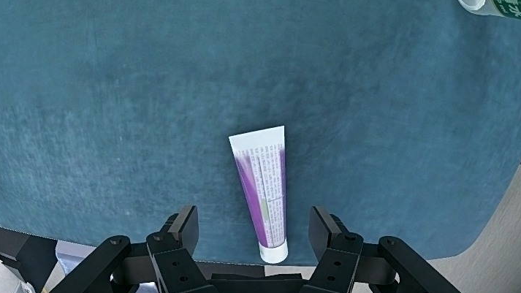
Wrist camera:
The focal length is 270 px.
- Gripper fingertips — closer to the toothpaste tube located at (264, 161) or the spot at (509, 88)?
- Pretty sure it's the toothpaste tube located at (264, 161).
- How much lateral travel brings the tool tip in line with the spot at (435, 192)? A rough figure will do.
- Looks like 10 inches right.
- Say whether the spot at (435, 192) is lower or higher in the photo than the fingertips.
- The spot at (435, 192) is higher in the photo.
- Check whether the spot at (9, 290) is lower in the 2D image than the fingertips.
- Yes.
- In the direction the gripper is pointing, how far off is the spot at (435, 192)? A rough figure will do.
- Something like 6 inches.
